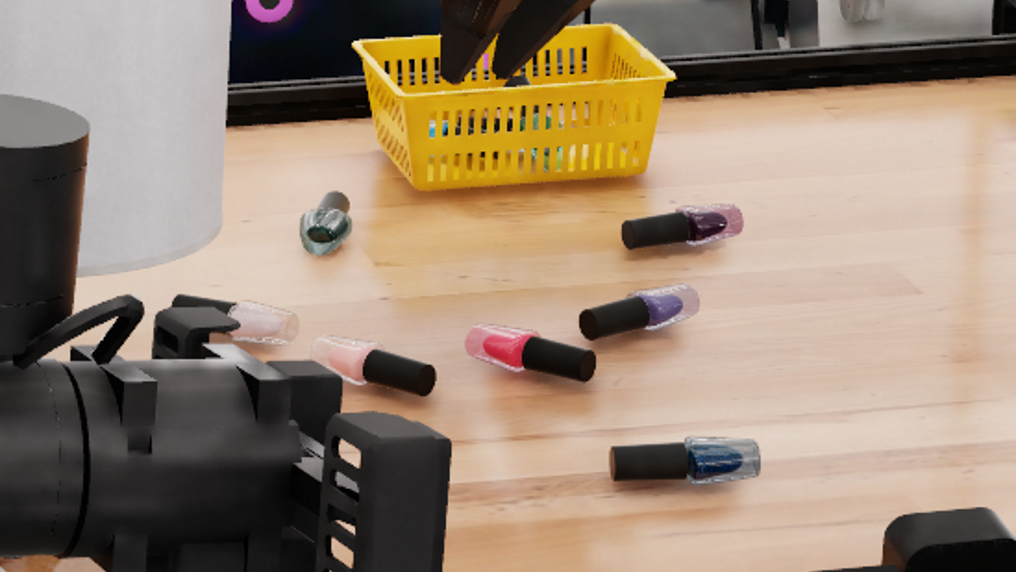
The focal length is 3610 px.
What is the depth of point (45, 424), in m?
1.02
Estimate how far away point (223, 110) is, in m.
1.33
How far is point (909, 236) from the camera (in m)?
1.84
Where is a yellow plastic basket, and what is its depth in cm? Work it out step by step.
Location: (620, 152)
Edge pixels: (372, 116), (662, 96)
Apparent span = sqrt((662 - 372)^2 + (116 - 96)^2) = 291 px
True span ≈ 15.9 cm
Distance from the camera = focal length * true span / apparent span = 3610 * 15.9 / 291 = 197.2 cm
